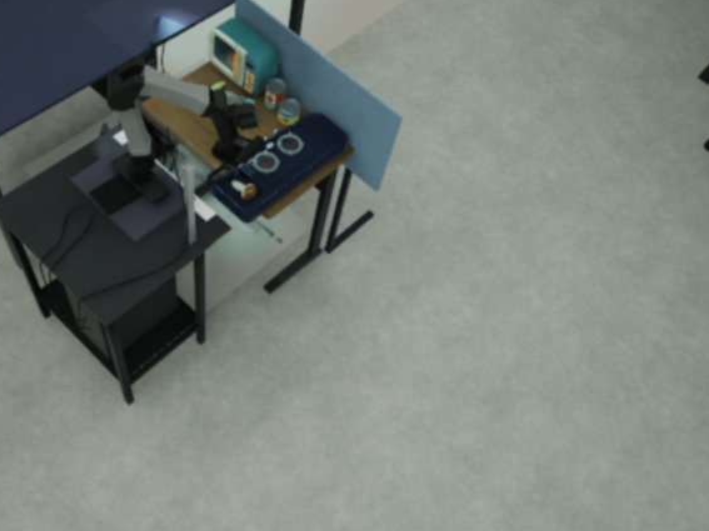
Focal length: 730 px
the depth at the dark blue toy stove at (289, 150)? It's 7.5 ft away.
Compare the depth of the surface at (344, 228) and the surface at (291, 40). Which is farther? My answer is the surface at (344, 228).
What distance separates the surface at (5, 471) from the camera? Somewhere near 7.7 ft.
How far do you reckon the surface at (251, 55) is from the dark blue toy stove at (289, 150)? The distance is about 1.1 ft.
what's the real distance the surface at (662, 465) to the surface at (266, 431) Looks like 4.8 ft.
How far into the scene is the surface at (266, 431), counting from the camera? The surface at (266, 431) sits about 8.4 ft away.
Would the surface at (251, 55) be farther from the viewpoint than the surface at (662, 465)? No.
What depth would a depth sensor at the camera report for the surface at (279, 111)? It's about 7.8 ft away.
